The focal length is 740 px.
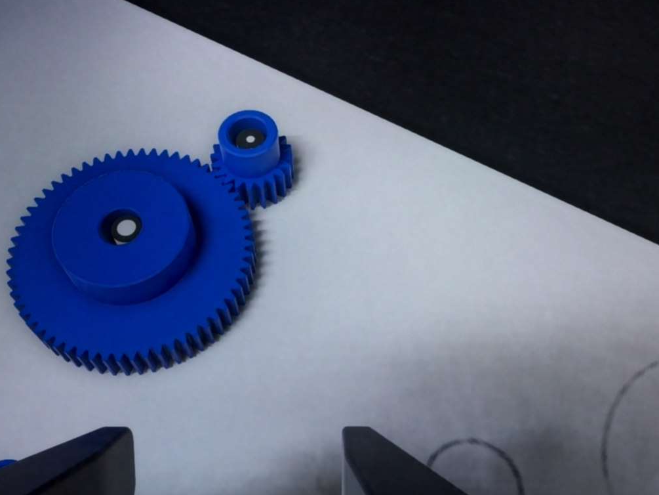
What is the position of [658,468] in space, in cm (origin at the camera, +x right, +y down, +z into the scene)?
(7.6, 5.1, 17.0)

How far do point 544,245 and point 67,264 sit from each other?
0.123 m

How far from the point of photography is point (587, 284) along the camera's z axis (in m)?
0.194

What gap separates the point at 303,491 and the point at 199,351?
0.141 feet

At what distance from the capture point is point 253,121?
19.6cm

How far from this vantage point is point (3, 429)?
175 millimetres

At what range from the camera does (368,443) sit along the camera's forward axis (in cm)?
9.6

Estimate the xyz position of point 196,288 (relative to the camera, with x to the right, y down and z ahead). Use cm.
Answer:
(-3.3, 1.0, 18.2)

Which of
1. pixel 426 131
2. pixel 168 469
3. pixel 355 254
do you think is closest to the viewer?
pixel 168 469

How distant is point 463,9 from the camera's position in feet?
0.804

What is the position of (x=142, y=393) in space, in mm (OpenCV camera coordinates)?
(-46, 36, 179)

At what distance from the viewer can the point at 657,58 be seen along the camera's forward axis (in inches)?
9.31

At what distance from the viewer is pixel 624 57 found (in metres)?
0.237

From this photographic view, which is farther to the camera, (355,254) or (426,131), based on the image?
(426,131)

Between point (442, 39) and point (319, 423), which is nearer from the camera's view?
point (319, 423)

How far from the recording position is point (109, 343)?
175 millimetres

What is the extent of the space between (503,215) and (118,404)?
0.113m

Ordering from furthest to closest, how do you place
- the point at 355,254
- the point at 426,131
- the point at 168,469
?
the point at 426,131 > the point at 355,254 > the point at 168,469

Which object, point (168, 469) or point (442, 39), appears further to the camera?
point (442, 39)

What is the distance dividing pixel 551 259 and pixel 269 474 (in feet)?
0.303

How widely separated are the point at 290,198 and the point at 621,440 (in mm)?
105

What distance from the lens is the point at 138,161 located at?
201 mm

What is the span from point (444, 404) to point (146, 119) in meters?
0.120
